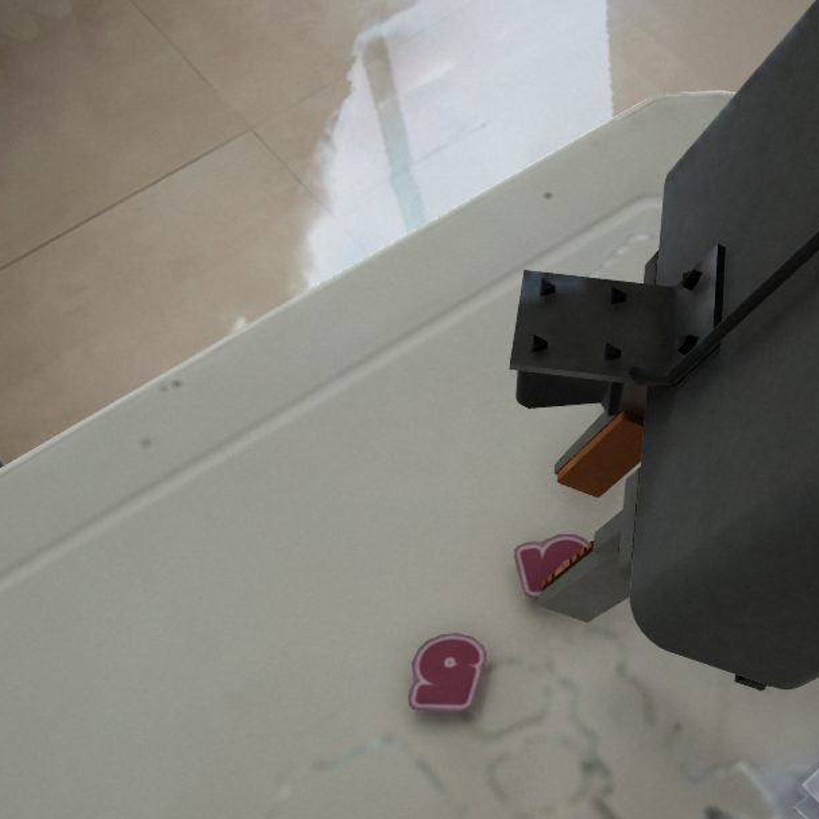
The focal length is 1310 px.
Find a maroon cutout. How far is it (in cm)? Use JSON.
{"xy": [448, 656], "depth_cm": 37.5}
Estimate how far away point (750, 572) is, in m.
0.239
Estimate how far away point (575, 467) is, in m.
0.369
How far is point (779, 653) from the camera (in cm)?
26.2
